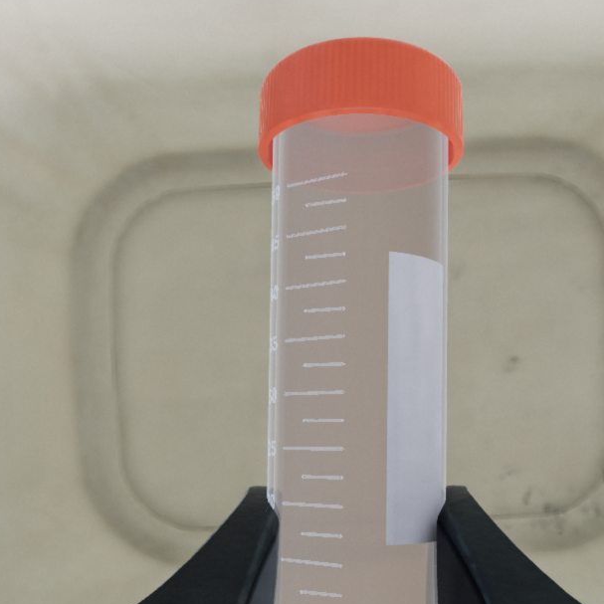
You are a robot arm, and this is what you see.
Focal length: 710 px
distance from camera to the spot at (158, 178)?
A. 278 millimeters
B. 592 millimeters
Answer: A. 278 millimeters
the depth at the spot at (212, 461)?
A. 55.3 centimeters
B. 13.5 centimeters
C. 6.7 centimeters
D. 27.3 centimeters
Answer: D. 27.3 centimeters
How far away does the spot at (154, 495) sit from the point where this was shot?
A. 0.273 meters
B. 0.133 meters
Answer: A. 0.273 meters
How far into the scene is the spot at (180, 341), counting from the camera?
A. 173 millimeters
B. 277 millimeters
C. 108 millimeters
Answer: B. 277 millimeters
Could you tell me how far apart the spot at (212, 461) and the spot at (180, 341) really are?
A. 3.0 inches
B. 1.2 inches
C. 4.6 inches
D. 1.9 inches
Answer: D. 1.9 inches
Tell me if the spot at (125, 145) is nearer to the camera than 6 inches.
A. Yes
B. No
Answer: B. No
